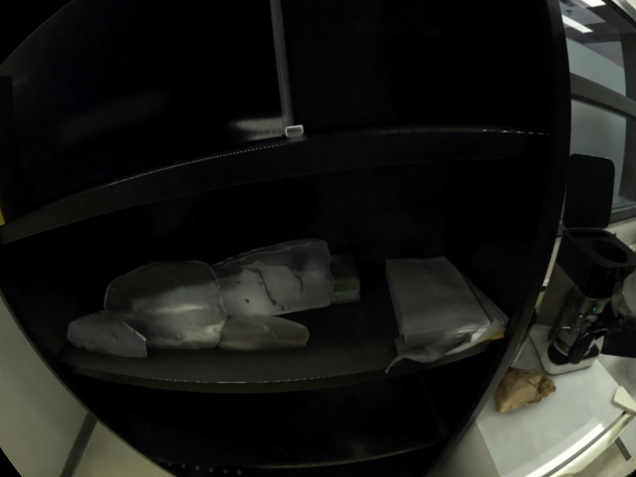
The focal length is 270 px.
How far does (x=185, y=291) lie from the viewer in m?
0.336

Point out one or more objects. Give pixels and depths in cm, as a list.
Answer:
- crumpled brown paper bag [516, 393]: 42.7 cm

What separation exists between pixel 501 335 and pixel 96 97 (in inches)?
24.98

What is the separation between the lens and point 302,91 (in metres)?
0.432

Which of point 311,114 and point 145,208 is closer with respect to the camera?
point 311,114

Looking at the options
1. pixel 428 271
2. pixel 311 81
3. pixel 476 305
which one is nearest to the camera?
pixel 476 305

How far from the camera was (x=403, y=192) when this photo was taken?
52.2 cm

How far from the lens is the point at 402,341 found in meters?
0.345

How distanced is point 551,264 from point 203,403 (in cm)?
138.0

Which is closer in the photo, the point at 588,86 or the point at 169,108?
the point at 169,108

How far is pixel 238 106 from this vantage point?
23.9 centimetres

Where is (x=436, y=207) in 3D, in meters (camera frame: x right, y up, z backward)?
(0.256, 0.065, -0.539)

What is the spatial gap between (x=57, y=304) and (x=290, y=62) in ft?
2.357

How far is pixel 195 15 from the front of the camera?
0.628 ft

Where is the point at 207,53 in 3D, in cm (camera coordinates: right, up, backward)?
(-11.3, 18.6, -21.3)

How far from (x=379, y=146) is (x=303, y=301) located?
9.96 inches

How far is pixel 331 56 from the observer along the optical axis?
1.331ft

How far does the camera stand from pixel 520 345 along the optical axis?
0.506 m
